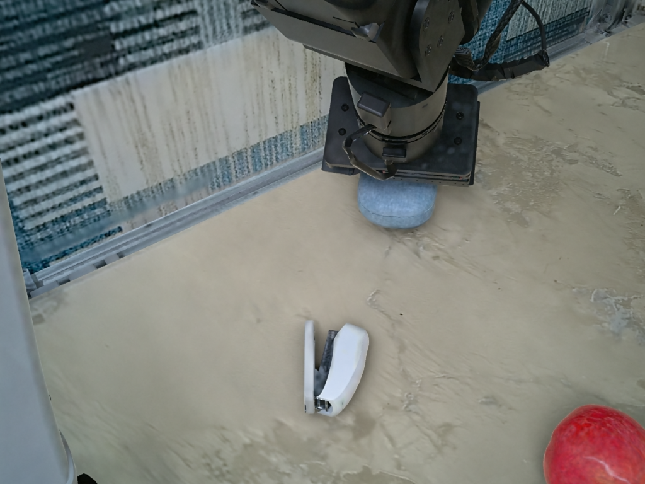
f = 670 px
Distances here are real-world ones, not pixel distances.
Operator: I'm wondering how far the spot at pixel column 502, row 234 is from the spot at pixel column 465, row 92.
Robot: Approx. 119 millimetres
Operator: I'm wondering how far the spot at pixel column 229, row 457 is from the spot at pixel column 547, row 360.
Robot: Approx. 212 millimetres
Operator: I'm wondering how far the spot at pixel column 312, row 11 is from the spot at pixel column 574, row 316.
Robot: Approx. 295 millimetres
Operator: Depth-wise, which is further back, the spot at pixel column 502, row 234 or the spot at pixel column 547, row 360?
Robot: The spot at pixel column 502, row 234
Operator: I'd like the distance from the camera to the spot at pixel column 312, row 11.
Robot: Approx. 278 millimetres
Operator: From where this photo was taken, how far away is the spot at pixel column 582, row 153?
Robot: Approx. 582 millimetres
Operator: Which object lies further away from the lens, the spot at pixel column 229, row 457 or the spot at pixel column 574, row 316?
Robot: The spot at pixel column 574, row 316
Operator: What's the camera depth reading for the spot at pixel column 465, row 92?
Robot: Approx. 464 millimetres
